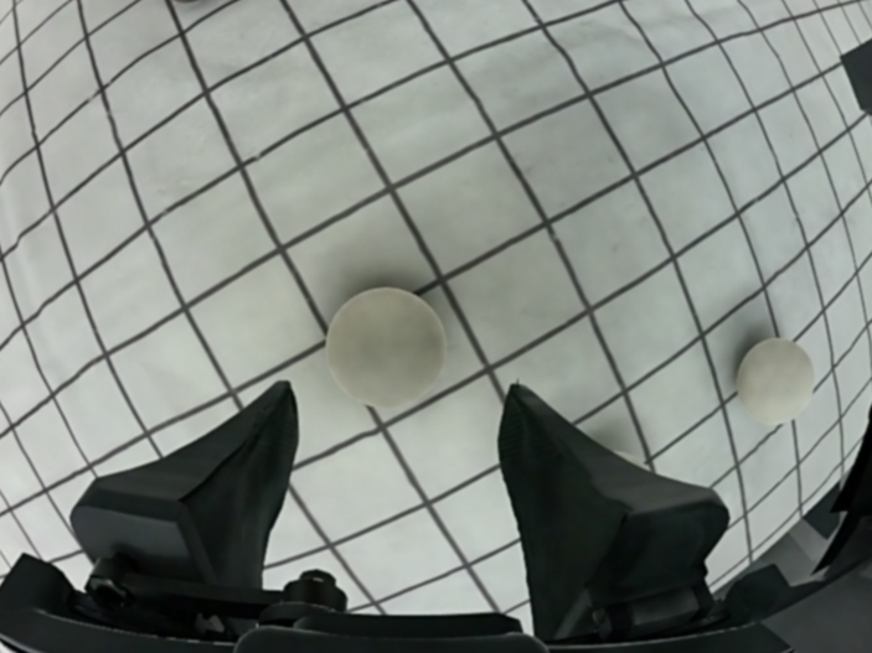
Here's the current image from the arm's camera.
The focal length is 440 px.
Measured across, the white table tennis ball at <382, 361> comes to 0.038 meters.
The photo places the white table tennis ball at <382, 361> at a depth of 0.127 meters.
